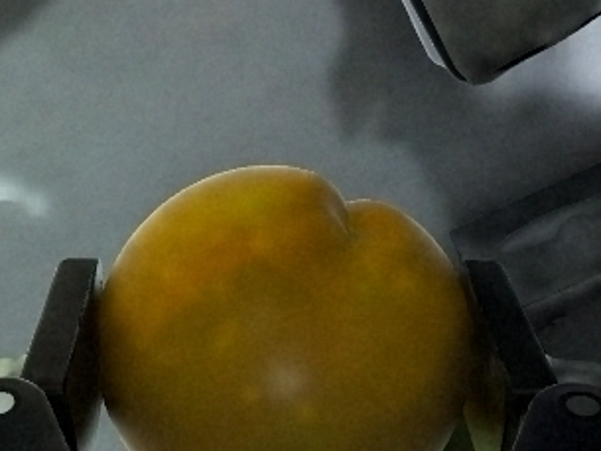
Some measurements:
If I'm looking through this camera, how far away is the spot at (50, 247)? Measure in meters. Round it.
About 0.26 meters.
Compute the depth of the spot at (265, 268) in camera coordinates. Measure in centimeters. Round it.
Approximately 14 centimeters.
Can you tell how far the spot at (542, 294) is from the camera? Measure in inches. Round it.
I'd estimate 9 inches.
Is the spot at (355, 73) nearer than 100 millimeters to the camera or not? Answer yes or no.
no
